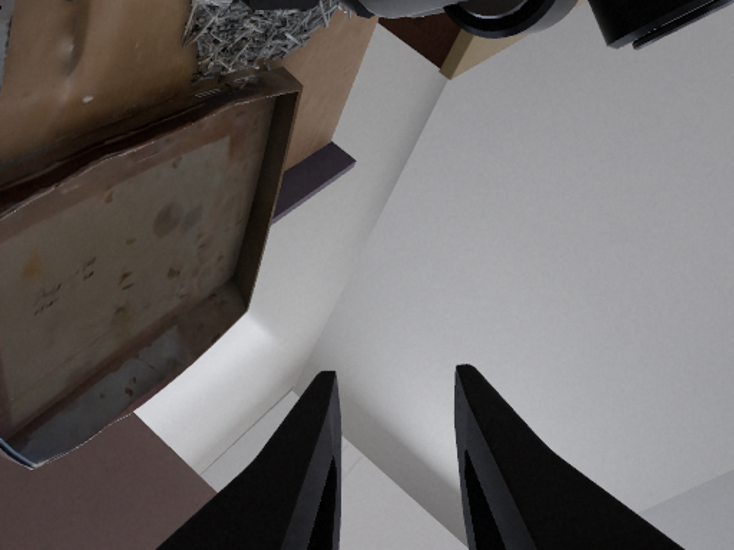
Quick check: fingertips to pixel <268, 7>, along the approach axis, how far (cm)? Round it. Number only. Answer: 27
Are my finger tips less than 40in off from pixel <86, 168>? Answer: Yep.
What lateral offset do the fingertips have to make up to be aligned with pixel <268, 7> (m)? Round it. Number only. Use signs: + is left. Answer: +0.06
